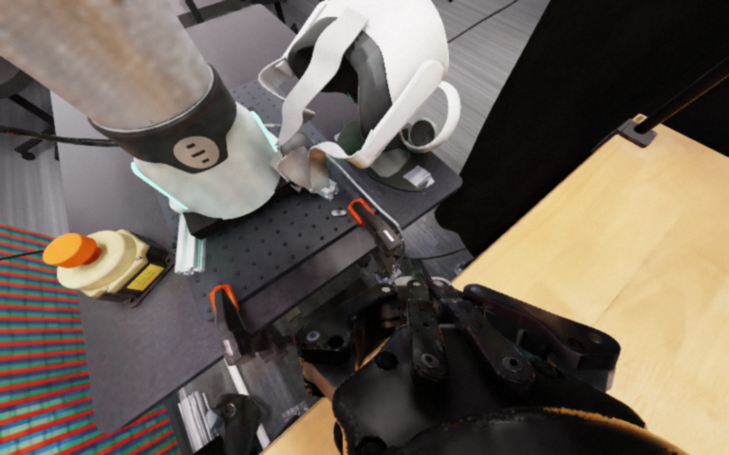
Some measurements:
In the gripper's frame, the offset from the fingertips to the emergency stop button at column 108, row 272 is 14.1 inches to the left, 1.7 inches down and 2.6 inches forward.
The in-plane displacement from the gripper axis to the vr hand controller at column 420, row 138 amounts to 1.5 inches to the right and 5.0 inches up.
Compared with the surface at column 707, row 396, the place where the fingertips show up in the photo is higher.
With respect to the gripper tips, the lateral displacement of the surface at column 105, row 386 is 14.3 inches to the left.
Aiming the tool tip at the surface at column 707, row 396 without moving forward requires 13.2 inches to the right and 6.3 inches down.
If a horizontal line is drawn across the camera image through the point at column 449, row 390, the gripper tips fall above it.
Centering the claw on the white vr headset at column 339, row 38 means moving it 2.7 inches to the left and 8.1 inches up.
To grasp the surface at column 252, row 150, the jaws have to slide left.
